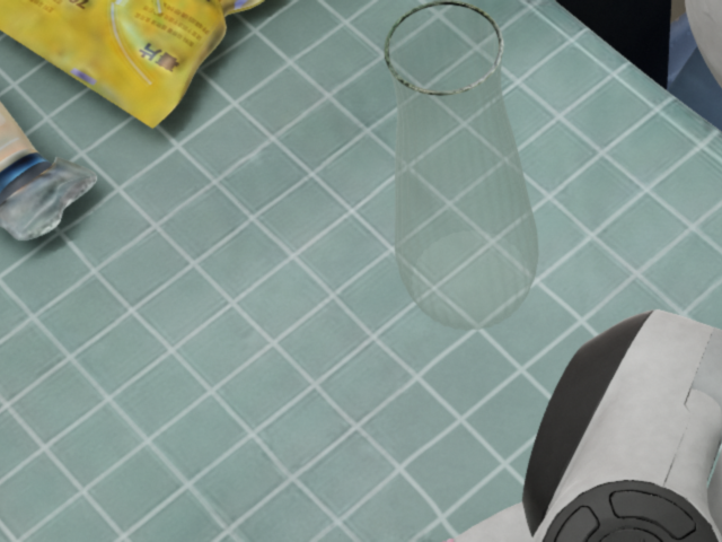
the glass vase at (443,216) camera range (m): 1.15
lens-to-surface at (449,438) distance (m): 1.21
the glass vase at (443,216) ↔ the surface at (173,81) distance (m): 0.27
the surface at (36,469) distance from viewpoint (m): 1.23
